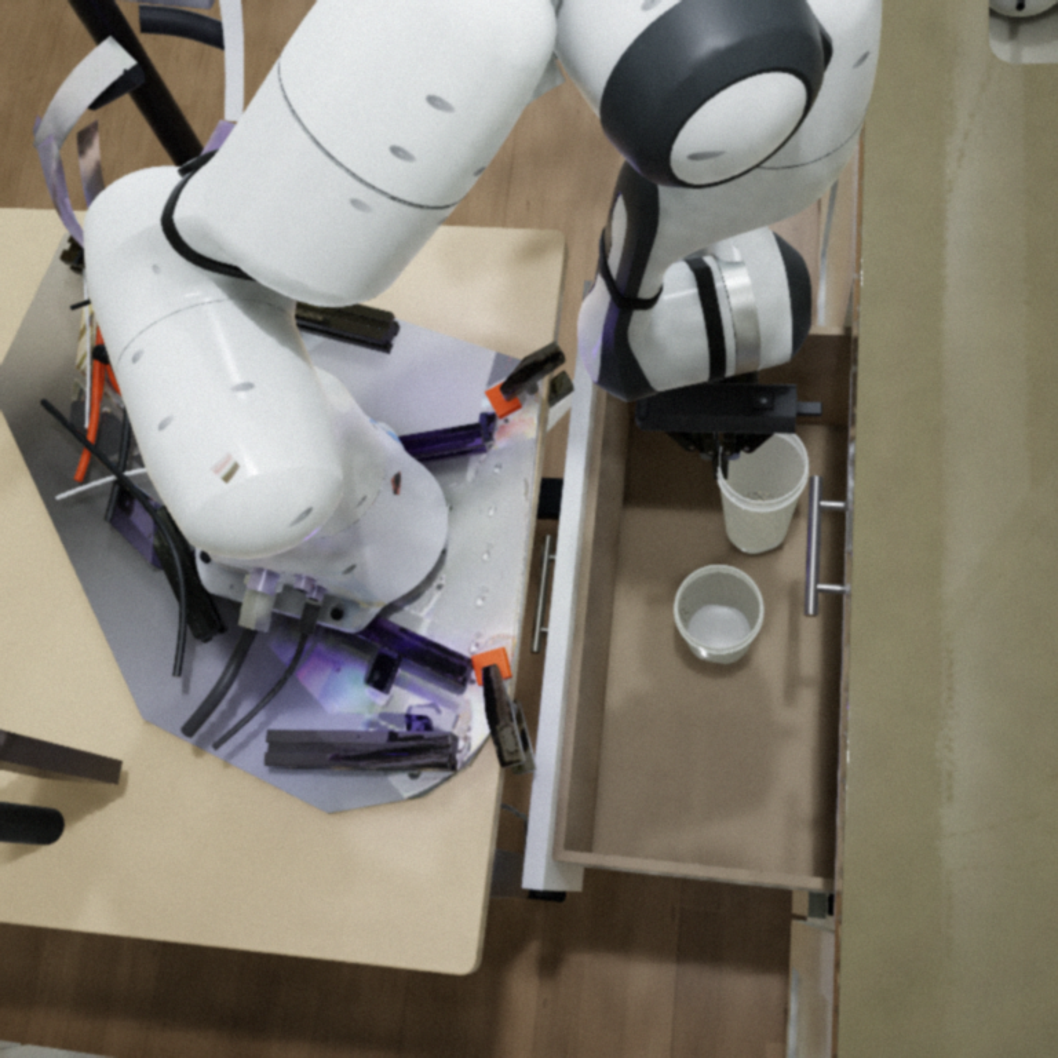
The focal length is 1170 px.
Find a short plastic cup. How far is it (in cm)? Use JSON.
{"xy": [726, 624], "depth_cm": 132.3}
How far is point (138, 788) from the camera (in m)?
1.027
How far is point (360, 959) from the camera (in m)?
0.955
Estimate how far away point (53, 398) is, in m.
1.145
